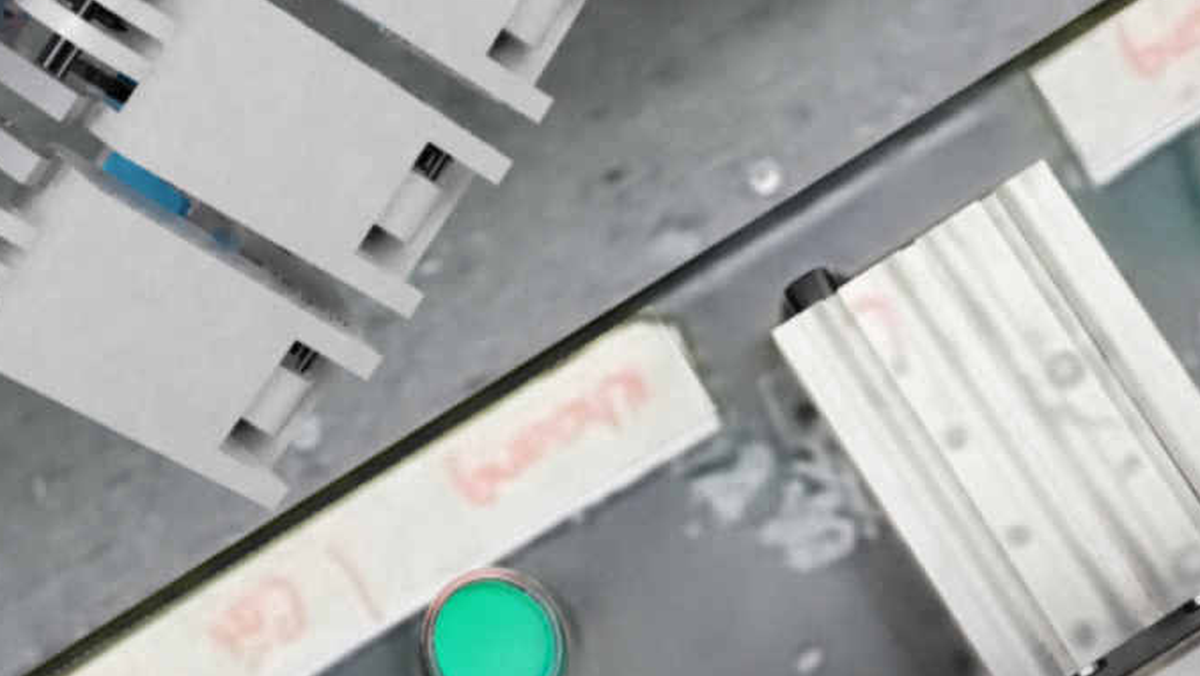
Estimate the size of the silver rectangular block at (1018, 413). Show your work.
Real size ≈ 7.8 cm
Edges: (911, 246), (1153, 624)
Apparent size = √((1153 - 911)² + (624 - 246)²) = 449 px
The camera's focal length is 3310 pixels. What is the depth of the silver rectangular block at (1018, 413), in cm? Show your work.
Depth = focal length · real size / apparent size = 3310 · 7.8 / 449 = 57.5 cm
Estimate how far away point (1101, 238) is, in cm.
60.6
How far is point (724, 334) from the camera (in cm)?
60.9
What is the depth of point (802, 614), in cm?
59.7
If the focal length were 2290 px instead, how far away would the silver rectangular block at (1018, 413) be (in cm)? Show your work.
Depth = focal length · real size / apparent size = 2290 · 7.8 / 449 = 39.8 cm
